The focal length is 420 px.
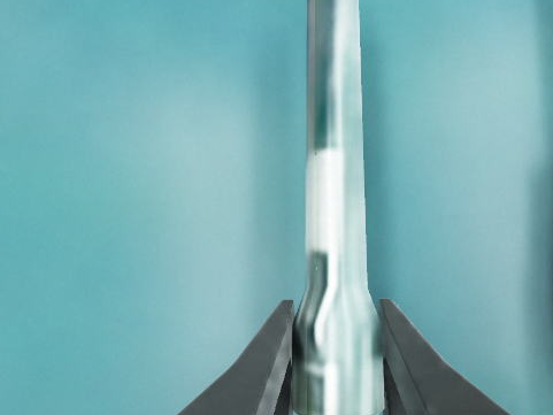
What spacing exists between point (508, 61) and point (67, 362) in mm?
205

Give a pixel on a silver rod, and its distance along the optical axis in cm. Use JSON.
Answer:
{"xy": [333, 168], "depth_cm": 10.4}

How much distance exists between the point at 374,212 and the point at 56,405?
5.26 inches

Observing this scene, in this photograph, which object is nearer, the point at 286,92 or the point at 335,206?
the point at 335,206

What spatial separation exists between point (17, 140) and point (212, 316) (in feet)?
0.358

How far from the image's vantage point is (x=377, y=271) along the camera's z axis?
0.150m

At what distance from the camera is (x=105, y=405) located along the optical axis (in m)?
0.151

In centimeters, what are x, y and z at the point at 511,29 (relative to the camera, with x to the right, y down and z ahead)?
(9.8, -7.3, 17.1)

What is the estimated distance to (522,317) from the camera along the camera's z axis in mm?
138

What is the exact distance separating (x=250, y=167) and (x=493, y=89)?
0.102 meters

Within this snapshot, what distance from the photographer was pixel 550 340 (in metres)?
0.134

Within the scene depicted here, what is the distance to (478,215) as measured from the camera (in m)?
0.151

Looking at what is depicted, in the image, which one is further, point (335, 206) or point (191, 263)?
point (191, 263)

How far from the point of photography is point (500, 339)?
137mm

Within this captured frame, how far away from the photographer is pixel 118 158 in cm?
17.9

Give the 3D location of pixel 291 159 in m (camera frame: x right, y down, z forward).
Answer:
(0.007, -0.018, 0.168)

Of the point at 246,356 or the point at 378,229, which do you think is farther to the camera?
the point at 378,229

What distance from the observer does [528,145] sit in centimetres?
15.6
